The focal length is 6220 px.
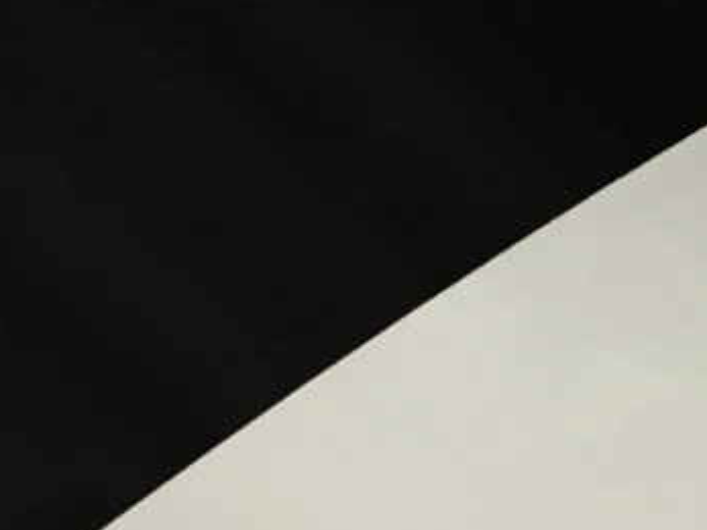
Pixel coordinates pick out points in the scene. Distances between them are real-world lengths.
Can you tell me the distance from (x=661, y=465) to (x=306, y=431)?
0.053 metres

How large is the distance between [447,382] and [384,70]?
1.020 meters

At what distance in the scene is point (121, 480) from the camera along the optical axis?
182.9cm

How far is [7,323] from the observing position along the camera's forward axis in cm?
187.6

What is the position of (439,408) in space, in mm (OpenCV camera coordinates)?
(13, 21, 909)

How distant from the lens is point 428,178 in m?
1.896

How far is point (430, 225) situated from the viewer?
1883 mm

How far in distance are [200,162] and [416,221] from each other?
7.4 centimetres

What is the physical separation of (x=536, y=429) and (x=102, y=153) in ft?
3.350

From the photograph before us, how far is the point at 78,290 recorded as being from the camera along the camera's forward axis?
1881 millimetres

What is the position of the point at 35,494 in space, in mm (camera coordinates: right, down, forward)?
(-93, 67, 1829)

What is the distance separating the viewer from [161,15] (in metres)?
1.956

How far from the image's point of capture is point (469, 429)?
0.906 meters

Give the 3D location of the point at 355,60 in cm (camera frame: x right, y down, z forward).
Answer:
(0.1, -6.4, 193.3)

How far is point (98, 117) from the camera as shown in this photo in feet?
6.330

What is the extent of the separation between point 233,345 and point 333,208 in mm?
60

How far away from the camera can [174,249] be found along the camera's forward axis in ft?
6.195
